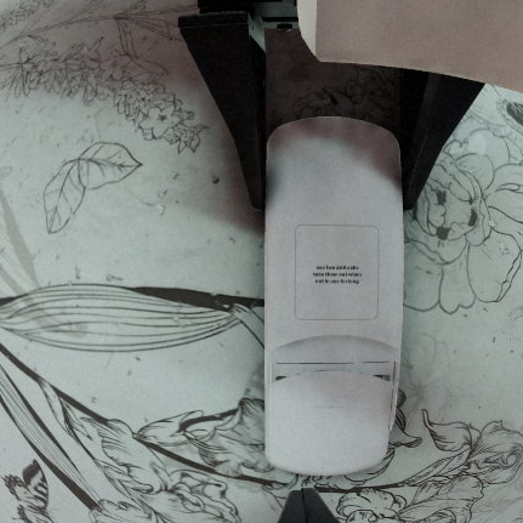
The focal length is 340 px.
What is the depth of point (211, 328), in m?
0.150
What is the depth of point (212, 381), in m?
0.149
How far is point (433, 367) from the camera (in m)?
0.147
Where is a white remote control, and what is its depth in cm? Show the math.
Location: (327, 189)
Opposite edges: (264, 274), (404, 274)
Span in pixels = 404 − 264 = 140 px
True span ≈ 5.5 cm
Depth = focal length × true span / span in pixels = 340 × 5.5 / 140 = 13.4 cm
